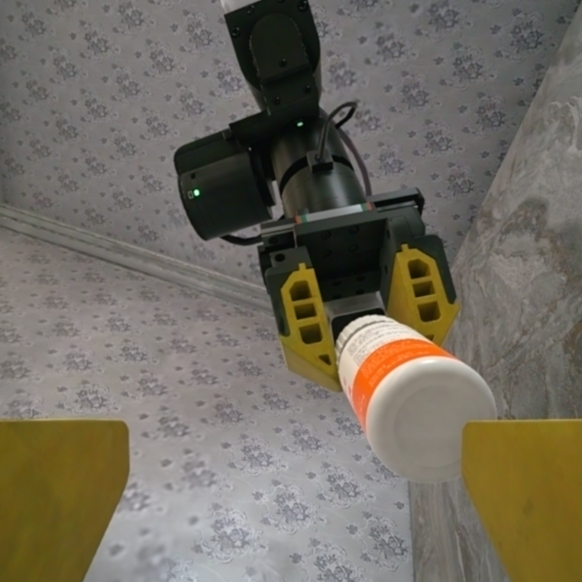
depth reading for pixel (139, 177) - 33.5 in
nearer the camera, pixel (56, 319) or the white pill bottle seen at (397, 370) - The white pill bottle seen at (397, 370)
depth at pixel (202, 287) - 35.3 in
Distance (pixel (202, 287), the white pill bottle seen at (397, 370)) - 31.5 in
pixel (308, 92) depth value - 10.5 in
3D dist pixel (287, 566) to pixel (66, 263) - 29.3 in
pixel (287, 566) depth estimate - 18.3 in
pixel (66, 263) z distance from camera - 34.8 in
